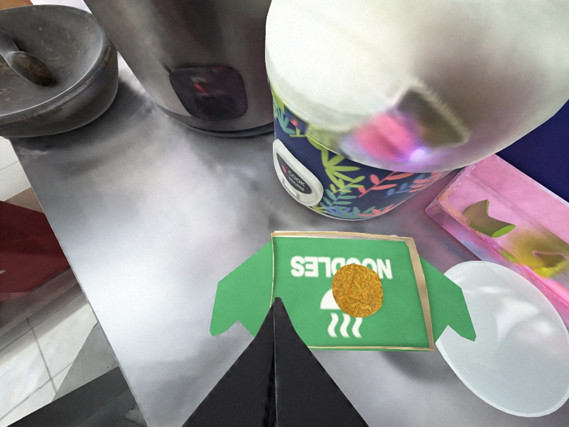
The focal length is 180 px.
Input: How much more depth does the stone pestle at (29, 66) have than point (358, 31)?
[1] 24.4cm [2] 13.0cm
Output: 1
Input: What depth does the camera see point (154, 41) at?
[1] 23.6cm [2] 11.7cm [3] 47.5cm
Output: 1
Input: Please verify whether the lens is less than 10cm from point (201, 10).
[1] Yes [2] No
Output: 2
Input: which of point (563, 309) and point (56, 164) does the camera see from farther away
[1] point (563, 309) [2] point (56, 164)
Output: 2
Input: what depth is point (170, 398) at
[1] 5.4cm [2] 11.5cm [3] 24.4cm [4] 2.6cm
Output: 3
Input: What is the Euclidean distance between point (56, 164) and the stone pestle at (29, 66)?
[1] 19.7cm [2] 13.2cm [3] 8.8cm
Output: 1
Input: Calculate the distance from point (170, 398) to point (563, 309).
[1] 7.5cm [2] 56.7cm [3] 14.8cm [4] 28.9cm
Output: 2
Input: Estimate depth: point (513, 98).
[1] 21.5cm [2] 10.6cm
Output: 2
